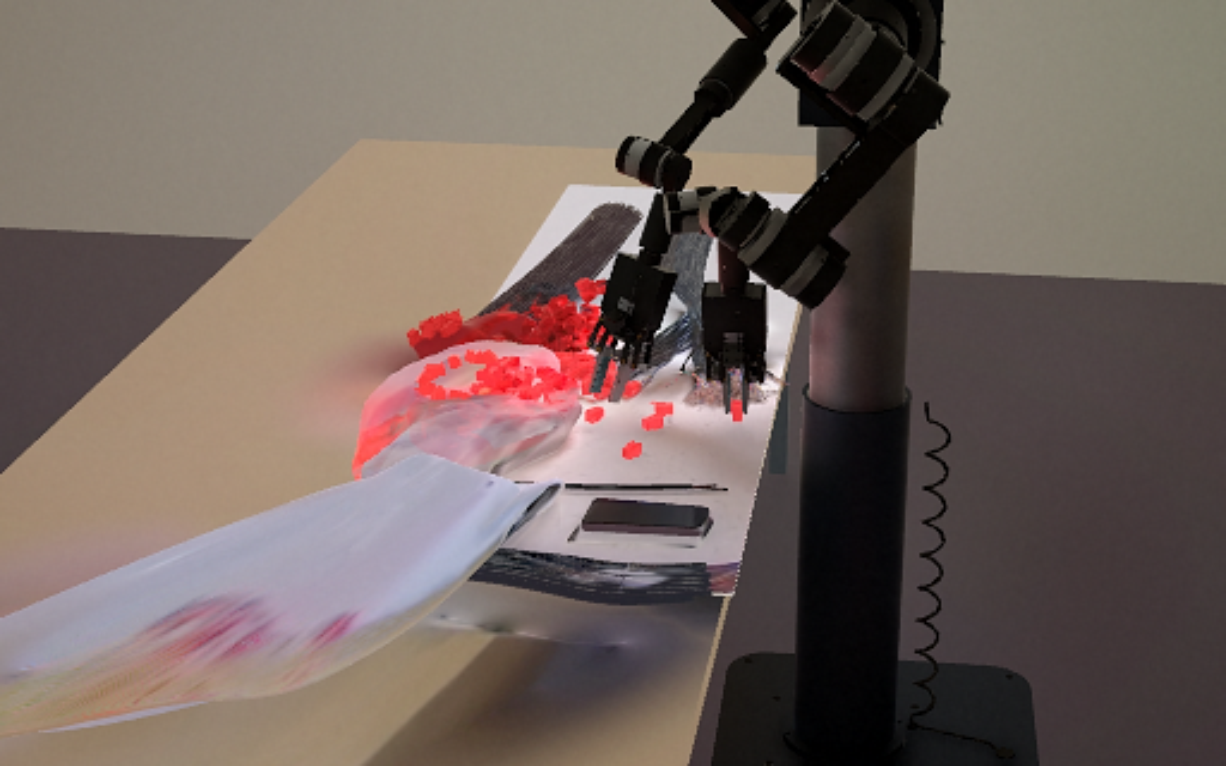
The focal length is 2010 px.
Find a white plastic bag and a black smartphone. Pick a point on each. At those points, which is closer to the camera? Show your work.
White plastic bag: pixel (245, 599), depth ≈ 241.0 cm
Black smartphone: pixel (638, 513), depth ≈ 274.1 cm
Depths: 241.0 < 274.1
Answer: white plastic bag
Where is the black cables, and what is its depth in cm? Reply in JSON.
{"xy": [654, 578], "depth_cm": 254.0}
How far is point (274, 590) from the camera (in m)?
2.431
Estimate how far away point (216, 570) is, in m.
2.471
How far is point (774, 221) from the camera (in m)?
2.410
